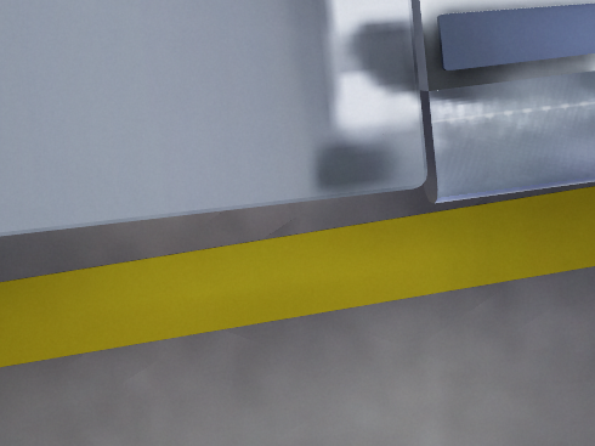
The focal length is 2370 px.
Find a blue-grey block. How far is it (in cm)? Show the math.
Pixel: (475, 41)
Opposite edges: (522, 8), (527, 60)
Span in pixels = √((527 − 522)² + (60 − 8)²) = 52 px
True span ≈ 2.6 cm
Depth = focal length × true span ÷ span in pixels = 2370 × 2.6 ÷ 52 = 118.5 cm
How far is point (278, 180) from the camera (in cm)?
118.0
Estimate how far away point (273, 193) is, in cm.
117.9
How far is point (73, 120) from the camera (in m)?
1.16
